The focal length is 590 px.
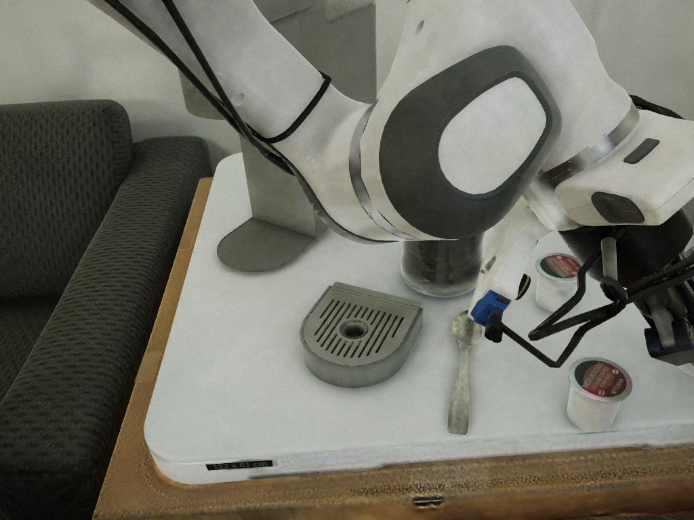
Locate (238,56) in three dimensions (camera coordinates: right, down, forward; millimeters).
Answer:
(-69, -131, 377)

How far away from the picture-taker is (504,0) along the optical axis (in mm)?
323

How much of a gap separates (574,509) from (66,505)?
50.6cm

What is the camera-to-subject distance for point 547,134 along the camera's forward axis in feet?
1.040

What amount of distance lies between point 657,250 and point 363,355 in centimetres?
26.8

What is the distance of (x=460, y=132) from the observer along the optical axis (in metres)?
0.302

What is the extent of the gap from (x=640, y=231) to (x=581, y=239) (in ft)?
0.117

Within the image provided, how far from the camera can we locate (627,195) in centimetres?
32.1

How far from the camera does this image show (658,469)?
0.509 m

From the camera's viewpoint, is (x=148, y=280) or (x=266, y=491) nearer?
(x=266, y=491)

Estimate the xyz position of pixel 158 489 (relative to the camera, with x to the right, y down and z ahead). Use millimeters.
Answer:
(-167, 203, 520)

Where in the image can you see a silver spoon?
(465, 326)

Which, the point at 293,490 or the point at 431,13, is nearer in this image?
the point at 431,13

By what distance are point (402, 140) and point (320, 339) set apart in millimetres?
302

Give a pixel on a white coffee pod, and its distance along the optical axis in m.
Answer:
(579, 407), 0.489 m

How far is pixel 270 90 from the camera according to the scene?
39.1 cm

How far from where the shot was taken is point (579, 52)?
0.337 meters

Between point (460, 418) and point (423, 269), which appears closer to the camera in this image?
point (460, 418)

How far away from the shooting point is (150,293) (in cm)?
79.7
